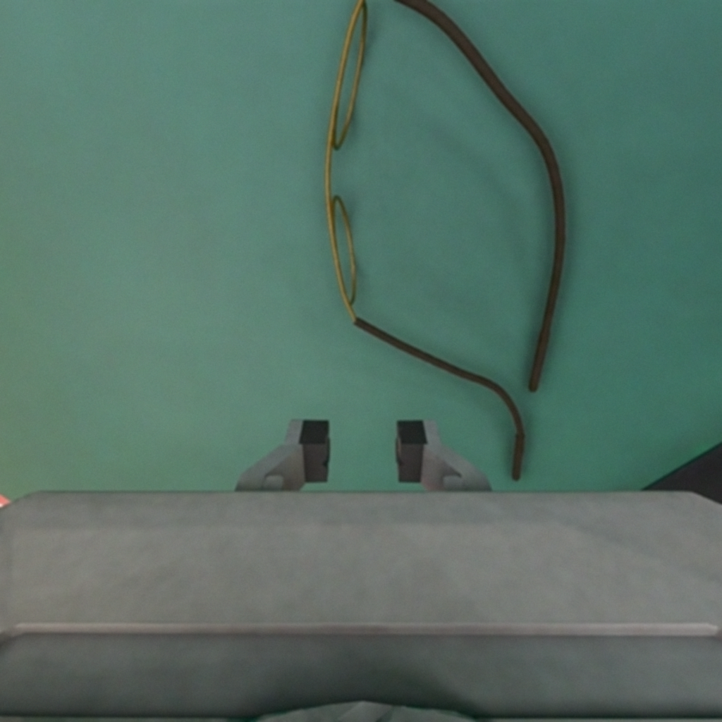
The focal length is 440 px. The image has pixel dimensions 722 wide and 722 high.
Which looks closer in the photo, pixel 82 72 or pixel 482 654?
pixel 482 654

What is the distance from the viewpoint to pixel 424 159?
193mm

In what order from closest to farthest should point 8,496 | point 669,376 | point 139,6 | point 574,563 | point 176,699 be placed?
point 176,699 → point 574,563 → point 139,6 → point 669,376 → point 8,496

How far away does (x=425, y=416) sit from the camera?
0.842 ft

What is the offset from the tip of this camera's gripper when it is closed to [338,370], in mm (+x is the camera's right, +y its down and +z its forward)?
(-14, -23, 79)

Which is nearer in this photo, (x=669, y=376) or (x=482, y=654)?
(x=482, y=654)

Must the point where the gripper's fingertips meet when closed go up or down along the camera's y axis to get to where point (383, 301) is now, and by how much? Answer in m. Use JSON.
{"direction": "up", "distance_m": 0.059}

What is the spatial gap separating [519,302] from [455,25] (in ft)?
0.389

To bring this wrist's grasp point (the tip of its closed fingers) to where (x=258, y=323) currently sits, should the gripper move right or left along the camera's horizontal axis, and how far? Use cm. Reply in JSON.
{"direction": "left", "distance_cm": 5.9}

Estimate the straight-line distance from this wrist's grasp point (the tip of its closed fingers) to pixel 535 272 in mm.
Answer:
114

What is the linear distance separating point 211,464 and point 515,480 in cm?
20.2

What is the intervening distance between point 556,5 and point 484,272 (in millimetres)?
103

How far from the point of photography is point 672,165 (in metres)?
0.179

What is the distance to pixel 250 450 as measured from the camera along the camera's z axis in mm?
292

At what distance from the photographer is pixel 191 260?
9.21 inches

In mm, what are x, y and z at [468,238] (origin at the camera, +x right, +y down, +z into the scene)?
(51, -58, 206)

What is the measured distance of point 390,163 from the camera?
0.196 meters

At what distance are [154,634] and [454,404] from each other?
190 millimetres

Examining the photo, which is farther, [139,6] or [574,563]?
[139,6]

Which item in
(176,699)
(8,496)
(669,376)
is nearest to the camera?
(176,699)

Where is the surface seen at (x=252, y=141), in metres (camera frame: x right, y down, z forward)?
(-0.050, -0.101, 0.201)

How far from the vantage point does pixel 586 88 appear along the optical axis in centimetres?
17.2

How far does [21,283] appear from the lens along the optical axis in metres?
0.258

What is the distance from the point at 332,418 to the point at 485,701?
197 millimetres

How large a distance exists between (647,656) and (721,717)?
1.2 centimetres

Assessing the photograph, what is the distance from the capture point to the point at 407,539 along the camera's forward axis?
0.105m

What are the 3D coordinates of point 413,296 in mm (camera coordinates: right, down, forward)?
(27, -33, 223)
